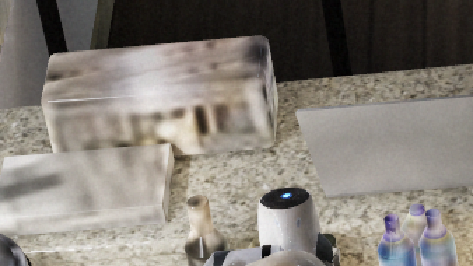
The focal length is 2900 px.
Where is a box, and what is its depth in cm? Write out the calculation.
Position in the image: (189, 101)
Edges: (43, 110), (276, 90)
Span in the image = √((276 - 43)² + (110 - 90)²) = 234 px
Real span ≈ 37.6 cm
Depth = focal length · real span / span in the image = 2900 · 37.6 / 234 = 466.0 cm
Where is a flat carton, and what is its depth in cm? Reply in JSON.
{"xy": [119, 179], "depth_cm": 463.9}
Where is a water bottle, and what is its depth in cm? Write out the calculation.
Position in the image: (399, 261)
Edges: (378, 253), (414, 247)
Span in the image = √((414 - 378)² + (253 - 247)²) = 36 px
Real span ≈ 5.6 cm
Depth = focal length · real span / span in the image = 2900 · 5.6 / 36 = 451.1 cm
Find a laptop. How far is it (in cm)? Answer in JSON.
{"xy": [447, 132], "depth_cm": 448.4}
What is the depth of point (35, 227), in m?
4.605
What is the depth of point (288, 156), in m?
4.706
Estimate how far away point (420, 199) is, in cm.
458.0
